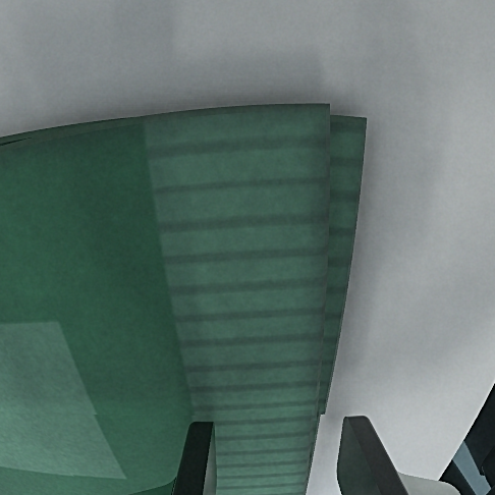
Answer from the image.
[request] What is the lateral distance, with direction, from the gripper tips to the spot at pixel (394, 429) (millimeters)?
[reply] 41 mm to the right
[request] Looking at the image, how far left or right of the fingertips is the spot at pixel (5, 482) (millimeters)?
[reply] 107 mm to the left
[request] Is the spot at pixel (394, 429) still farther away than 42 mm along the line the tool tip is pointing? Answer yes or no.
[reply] no
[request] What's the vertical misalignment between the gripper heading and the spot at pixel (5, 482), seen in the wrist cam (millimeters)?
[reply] 39 mm down
